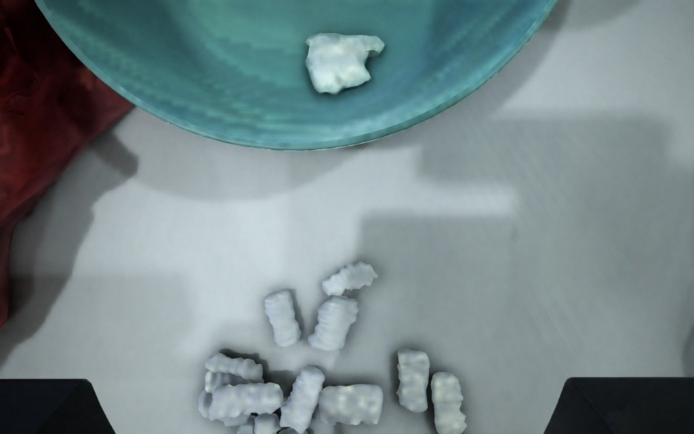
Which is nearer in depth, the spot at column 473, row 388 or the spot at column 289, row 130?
spot at column 289, row 130
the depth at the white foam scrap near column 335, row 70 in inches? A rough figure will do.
7
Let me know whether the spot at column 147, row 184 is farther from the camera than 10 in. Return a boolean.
False
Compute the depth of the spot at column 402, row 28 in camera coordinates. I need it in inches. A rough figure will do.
7
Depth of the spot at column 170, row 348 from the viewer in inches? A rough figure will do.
7
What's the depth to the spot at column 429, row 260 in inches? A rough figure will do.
7
